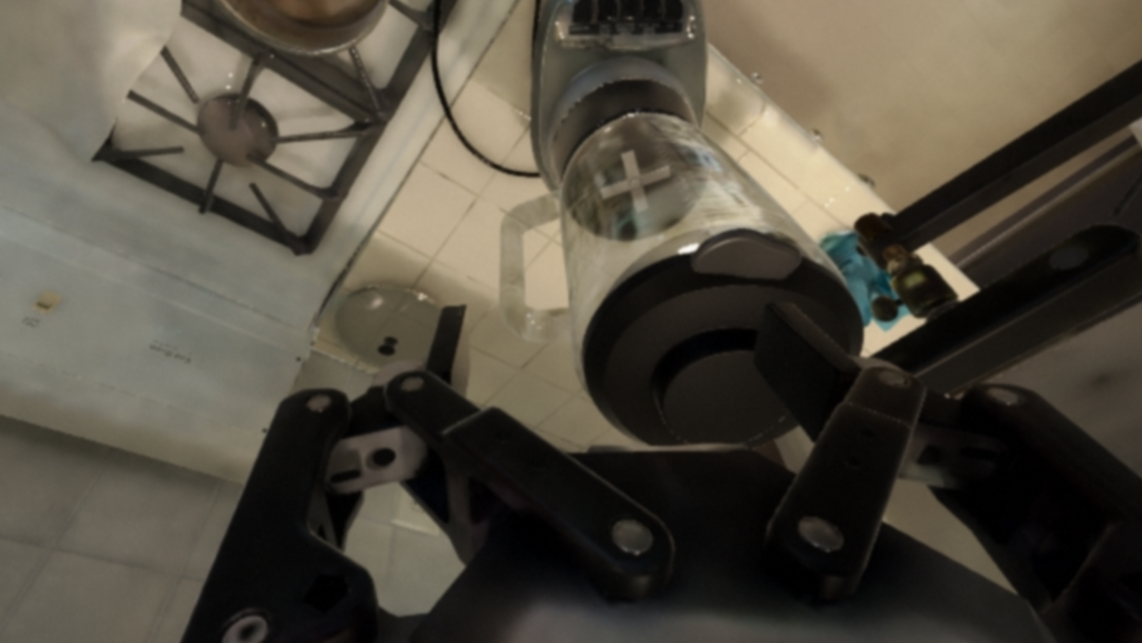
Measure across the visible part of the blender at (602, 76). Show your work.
Real size ≈ 14.8 cm
Opposite edges: (532, 76), (708, 76)
Size in the image = 708 − 532 = 176 px
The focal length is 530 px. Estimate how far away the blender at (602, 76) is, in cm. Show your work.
Distance from the camera = focal length × real size / size in the image = 530 × 14.8 / 176 = 44.6 cm
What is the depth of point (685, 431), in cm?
26.4
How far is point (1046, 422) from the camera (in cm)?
9.9
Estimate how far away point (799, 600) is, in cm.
7.1
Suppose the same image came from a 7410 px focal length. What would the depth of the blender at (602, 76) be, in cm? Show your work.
Distance from the camera = focal length × real size / size in the image = 7410 × 14.8 / 176 = 623.1 cm
